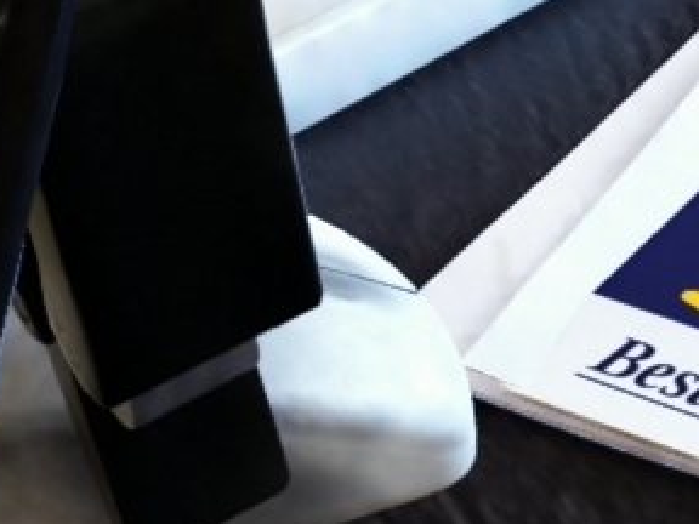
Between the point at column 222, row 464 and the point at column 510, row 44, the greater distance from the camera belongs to the point at column 510, row 44.
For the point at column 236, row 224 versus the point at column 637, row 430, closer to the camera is the point at column 236, row 224.
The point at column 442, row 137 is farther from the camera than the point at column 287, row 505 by 175 mm.
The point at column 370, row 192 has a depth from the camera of 643 mm.
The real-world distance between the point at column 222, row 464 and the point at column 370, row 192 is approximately 180 mm.
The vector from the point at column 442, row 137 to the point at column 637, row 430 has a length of 94 mm.
